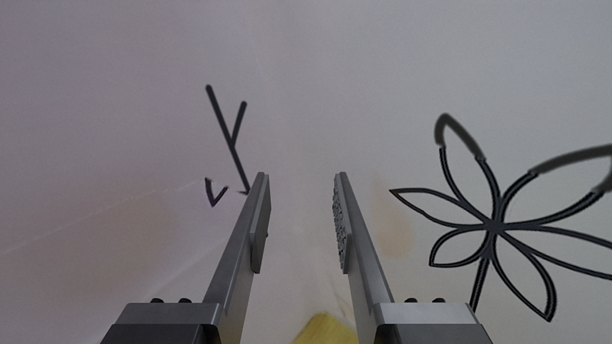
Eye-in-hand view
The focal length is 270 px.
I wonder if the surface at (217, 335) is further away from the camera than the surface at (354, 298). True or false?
false
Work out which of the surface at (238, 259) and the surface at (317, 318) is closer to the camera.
Going with the surface at (238, 259).
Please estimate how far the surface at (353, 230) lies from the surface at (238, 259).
Roughly 4.6 centimetres.
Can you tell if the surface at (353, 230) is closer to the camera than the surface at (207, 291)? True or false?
false
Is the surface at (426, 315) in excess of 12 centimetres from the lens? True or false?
false
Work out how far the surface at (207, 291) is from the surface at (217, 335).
Estimated: 1.6 centimetres.
